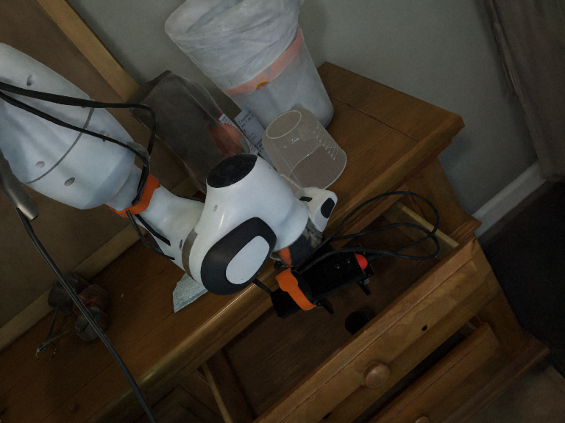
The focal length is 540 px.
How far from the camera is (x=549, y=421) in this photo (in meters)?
1.350

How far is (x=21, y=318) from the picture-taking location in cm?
119.9

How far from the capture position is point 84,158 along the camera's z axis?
517mm

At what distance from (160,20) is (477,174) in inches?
43.00

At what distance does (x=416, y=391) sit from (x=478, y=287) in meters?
0.417

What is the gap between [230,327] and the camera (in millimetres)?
962

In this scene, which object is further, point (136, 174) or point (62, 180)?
point (136, 174)

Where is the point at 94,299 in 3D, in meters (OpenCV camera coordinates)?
(-0.377, 0.178, 1.086)

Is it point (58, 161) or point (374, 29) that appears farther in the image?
point (374, 29)

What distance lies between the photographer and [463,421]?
1385 millimetres

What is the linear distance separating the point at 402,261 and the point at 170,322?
477 millimetres

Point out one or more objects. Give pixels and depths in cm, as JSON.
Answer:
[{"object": "measuring cups", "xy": [57, 300], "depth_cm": 118.4}]

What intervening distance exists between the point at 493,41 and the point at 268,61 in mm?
854

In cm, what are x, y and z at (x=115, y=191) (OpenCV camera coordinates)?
(-17.6, -2.1, 57.1)

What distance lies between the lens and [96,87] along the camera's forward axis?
3.544ft

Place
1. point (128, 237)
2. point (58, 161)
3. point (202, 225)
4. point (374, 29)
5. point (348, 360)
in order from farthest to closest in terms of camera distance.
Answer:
1. point (374, 29)
2. point (128, 237)
3. point (348, 360)
4. point (202, 225)
5. point (58, 161)

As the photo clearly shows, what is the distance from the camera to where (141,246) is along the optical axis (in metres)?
1.200

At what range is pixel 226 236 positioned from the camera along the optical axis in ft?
2.186
